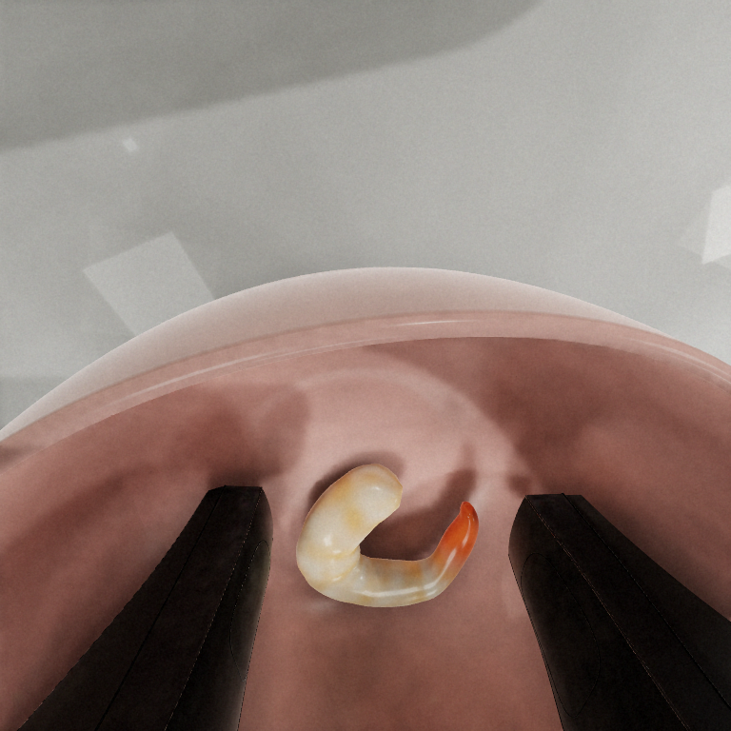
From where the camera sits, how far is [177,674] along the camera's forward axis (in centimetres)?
6.2

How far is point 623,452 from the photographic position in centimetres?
8.5

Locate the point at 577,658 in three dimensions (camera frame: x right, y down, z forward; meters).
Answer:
(0.035, 0.049, 0.069)

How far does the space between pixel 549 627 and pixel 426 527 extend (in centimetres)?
4.9

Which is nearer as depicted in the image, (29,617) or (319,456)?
(29,617)

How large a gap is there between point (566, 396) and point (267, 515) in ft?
0.243

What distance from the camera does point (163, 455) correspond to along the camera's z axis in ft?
0.289

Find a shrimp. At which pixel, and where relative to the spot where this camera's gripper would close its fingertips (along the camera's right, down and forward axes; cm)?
[331,554], offset (-1.4, 0.9, 0.0)

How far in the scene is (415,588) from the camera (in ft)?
0.361

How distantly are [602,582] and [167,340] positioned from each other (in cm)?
7.6

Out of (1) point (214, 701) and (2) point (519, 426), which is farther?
(2) point (519, 426)

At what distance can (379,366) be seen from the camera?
0.093 m

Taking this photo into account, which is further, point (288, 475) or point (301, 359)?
point (288, 475)

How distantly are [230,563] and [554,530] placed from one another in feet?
0.209

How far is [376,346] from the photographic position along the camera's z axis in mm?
88

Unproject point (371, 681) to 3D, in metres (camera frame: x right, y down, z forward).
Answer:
(0.002, 0.088, 0.116)

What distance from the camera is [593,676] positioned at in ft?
0.215

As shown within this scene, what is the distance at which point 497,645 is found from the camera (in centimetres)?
11.3
